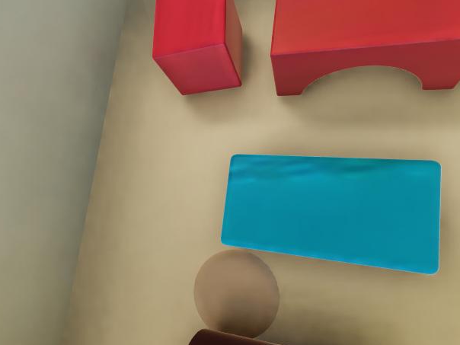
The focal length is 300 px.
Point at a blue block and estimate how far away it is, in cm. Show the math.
Pixel: (355, 195)
Opposite edges: (329, 260), (333, 156)
Size in pixels = sqrt((333 - 329)^2 + (260 - 156)^2) = 104 px
True size: about 2.9 cm
Depth = focal length * true size / size in pixels = 300 * 2.9 / 104 = 8.4 cm
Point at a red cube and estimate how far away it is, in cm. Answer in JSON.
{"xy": [183, 12], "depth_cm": 11.3}
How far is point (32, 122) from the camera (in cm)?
11.7
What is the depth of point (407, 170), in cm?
8.0
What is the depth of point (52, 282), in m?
0.133
